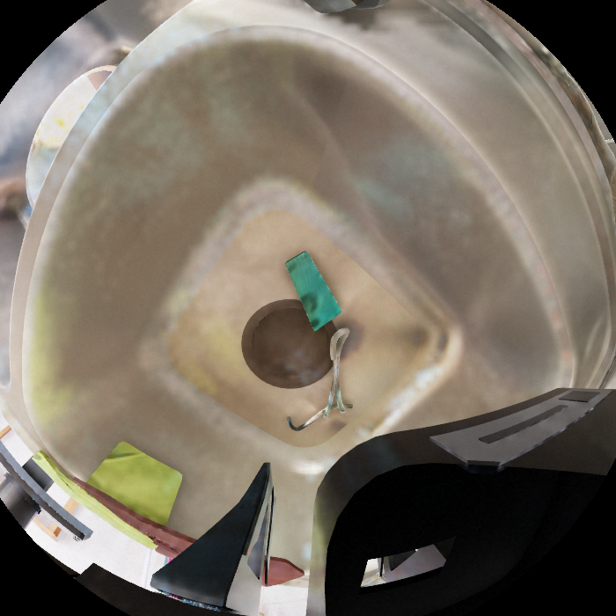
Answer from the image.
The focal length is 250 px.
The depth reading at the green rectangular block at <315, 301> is 225 mm.
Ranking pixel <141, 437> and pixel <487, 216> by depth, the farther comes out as pixel <141, 437>.
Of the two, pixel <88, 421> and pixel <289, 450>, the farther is pixel <289, 450>.
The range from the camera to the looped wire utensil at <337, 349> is 242 mm.
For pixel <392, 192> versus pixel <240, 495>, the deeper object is pixel <240, 495>.
